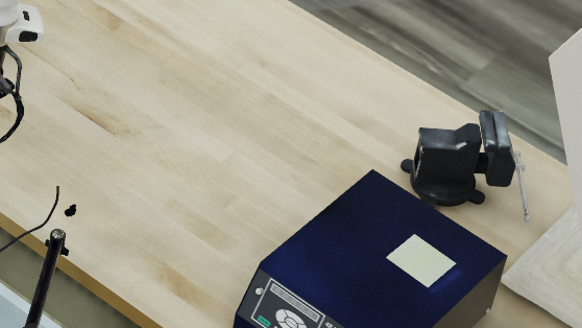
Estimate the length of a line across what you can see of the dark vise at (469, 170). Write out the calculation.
Actual span ≈ 20.5 cm
Edges: (410, 177), (524, 164)
Span in the image = √((524 − 410)² + (177 − 164)²) = 115 px
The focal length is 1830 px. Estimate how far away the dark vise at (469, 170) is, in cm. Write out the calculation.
Distance from the camera = focal length × actual span ÷ span in the image = 1830 × 20.5 ÷ 115 = 326.2 cm
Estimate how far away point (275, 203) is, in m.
3.217
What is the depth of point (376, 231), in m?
2.989
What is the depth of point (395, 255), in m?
2.954
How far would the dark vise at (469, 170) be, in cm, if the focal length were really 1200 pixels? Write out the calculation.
Distance from the camera = focal length × actual span ÷ span in the image = 1200 × 20.5 ÷ 115 = 213.9 cm
